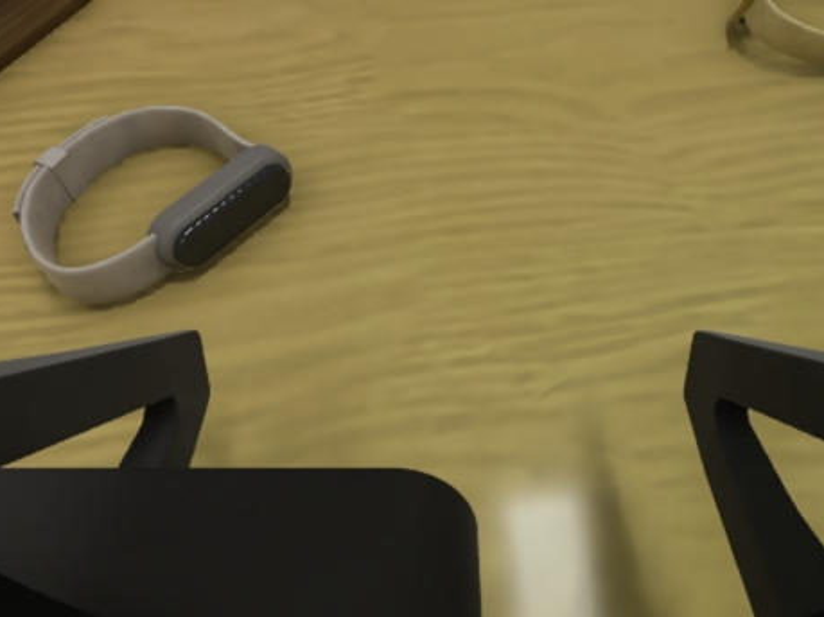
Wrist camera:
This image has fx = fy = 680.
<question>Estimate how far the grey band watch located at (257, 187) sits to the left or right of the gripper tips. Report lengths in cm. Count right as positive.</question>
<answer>-5.7</answer>
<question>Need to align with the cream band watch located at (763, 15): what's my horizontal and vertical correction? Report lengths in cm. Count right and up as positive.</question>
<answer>+11.2, +5.4</answer>
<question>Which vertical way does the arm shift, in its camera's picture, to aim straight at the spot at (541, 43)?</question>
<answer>up</answer>
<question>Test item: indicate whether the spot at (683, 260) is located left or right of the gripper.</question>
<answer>right</answer>
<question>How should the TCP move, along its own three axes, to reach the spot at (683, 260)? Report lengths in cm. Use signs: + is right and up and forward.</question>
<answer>+7.1, -1.1, +8.2</answer>
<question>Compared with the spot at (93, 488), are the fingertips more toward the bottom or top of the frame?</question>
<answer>top</answer>
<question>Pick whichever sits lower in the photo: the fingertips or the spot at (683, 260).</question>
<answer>the fingertips</answer>
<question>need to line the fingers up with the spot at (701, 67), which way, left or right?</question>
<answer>right</answer>
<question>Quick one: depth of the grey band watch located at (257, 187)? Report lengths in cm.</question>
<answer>20.2</answer>
